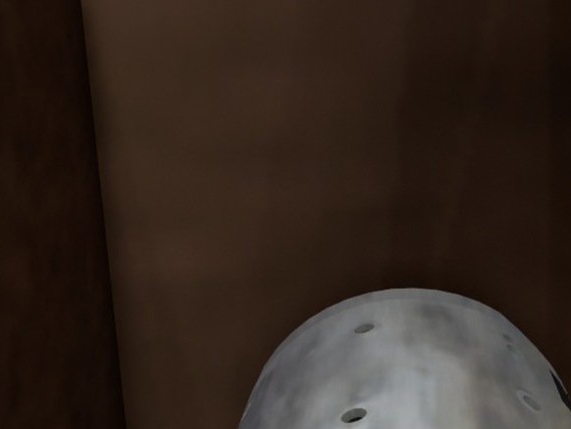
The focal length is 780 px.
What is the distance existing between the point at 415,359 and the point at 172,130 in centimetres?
7.2

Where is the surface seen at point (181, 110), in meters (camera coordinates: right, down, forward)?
(-0.018, -0.019, 0.146)

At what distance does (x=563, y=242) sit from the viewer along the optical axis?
0.14 m

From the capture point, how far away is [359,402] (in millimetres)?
87

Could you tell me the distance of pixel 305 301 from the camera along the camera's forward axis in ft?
0.50

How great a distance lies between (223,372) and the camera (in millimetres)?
160

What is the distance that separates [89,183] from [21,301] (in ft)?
0.10

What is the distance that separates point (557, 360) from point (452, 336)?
2.29 inches

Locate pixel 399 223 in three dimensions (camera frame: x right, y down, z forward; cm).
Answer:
(2.2, 0.2, 14.6)

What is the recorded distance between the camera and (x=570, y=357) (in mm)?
148

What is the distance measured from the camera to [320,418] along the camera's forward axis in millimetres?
87

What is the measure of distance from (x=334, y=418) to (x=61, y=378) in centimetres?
6.6

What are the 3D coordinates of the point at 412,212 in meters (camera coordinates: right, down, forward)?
(0.024, 0.000, 0.145)

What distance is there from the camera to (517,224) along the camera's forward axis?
0.14 meters

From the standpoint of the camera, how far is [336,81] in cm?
14.0

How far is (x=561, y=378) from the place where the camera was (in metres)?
0.15

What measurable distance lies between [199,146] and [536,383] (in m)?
0.08
